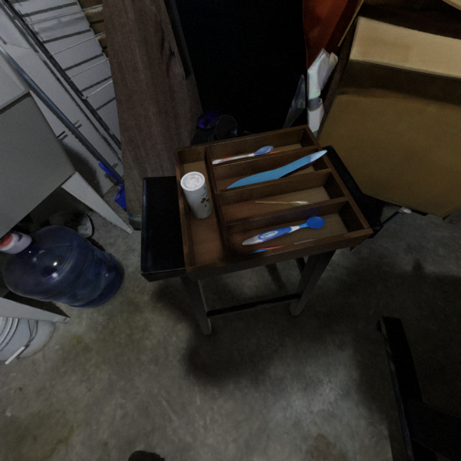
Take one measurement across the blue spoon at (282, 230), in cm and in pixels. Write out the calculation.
Physical size ≈ 15.6 cm
Endpoints: (245, 240), (324, 220)
Apparent size = √((324 - 245)² + (240 - 220)²) = 81 px
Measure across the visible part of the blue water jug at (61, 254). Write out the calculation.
Physical size ≈ 28.0 cm
Endpoints: (53, 301), (67, 227)
Apparent size = √((67 - 53)² + (301 - 227)²) = 75 px
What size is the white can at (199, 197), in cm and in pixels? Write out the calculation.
Physical size ≈ 9.3 cm
Endpoints: (189, 172), (207, 216)
Apparent size = √((207 - 189)² + (216 - 172)²) = 48 px
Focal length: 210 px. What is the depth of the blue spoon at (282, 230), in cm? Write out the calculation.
Depth = focal length × physical size / apparent size = 210 × 15.6 / 81 = 40.4 cm
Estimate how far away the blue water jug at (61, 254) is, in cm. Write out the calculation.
Depth = focal length × physical size / apparent size = 210 × 28.0 / 75 = 78.4 cm
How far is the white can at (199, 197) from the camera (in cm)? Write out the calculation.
Depth = focal length × physical size / apparent size = 210 × 9.3 / 48 = 40.7 cm
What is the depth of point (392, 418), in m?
0.767
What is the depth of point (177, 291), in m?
1.032
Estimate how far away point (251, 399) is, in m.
0.816
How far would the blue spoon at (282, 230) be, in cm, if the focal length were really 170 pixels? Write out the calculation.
Depth = focal length × physical size / apparent size = 170 × 15.6 / 81 = 32.7 cm
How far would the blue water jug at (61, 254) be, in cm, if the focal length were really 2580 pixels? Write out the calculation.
Depth = focal length × physical size / apparent size = 2580 × 28.0 / 75 = 963.2 cm
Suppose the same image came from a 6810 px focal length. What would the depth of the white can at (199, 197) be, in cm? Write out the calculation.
Depth = focal length × physical size / apparent size = 6810 × 9.3 / 48 = 1319.4 cm
